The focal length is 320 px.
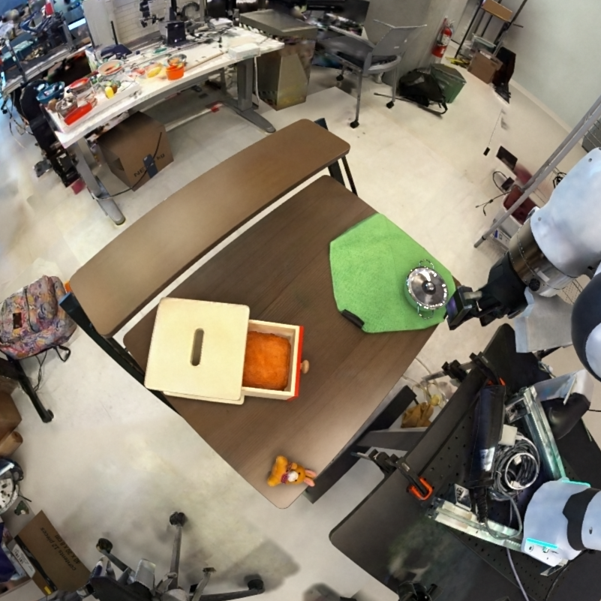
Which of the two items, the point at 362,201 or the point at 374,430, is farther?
the point at 374,430

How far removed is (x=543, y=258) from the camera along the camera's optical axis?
0.252 m

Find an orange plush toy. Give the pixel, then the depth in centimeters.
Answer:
(280, 473), 47.0 centimeters

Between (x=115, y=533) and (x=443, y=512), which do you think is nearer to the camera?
(x=443, y=512)

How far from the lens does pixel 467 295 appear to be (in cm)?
36.2

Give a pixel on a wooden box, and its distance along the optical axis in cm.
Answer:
(184,343), 45.7 cm

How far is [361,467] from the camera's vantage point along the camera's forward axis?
1.142m

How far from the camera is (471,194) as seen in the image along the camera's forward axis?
5.973ft

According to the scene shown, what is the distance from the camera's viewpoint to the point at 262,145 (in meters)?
0.619

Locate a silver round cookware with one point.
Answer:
(437,288)

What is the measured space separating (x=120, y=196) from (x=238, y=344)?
5.171 feet

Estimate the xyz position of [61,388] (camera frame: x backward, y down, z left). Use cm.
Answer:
(-112.2, 39.1, 110.2)

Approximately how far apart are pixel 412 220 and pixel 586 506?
1587 millimetres

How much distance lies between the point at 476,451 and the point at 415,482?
140mm

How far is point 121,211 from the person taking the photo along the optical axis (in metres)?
1.504

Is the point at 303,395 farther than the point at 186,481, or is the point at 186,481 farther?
the point at 186,481

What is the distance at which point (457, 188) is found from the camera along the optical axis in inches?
71.70

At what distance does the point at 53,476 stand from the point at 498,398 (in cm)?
167.2

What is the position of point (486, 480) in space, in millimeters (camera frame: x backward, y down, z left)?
(-427, 318, -329)

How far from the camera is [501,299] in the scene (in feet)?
1.098
